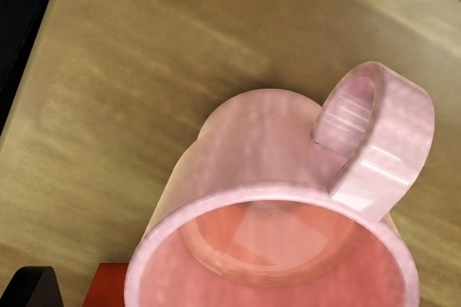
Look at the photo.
The off-center distance of the spot at (33, 129) from the gripper centerline is 7.2 cm left.
The straight-line distance between the gripper tips and the spot at (382, 31) is 7.2 cm.
The forward offset of the spot at (33, 129) from the gripper's fingertips along the approach axis is 5.2 cm.
The tool-frame vertical offset from the gripper line to the spot at (33, 129) comes out to 0.6 cm up.
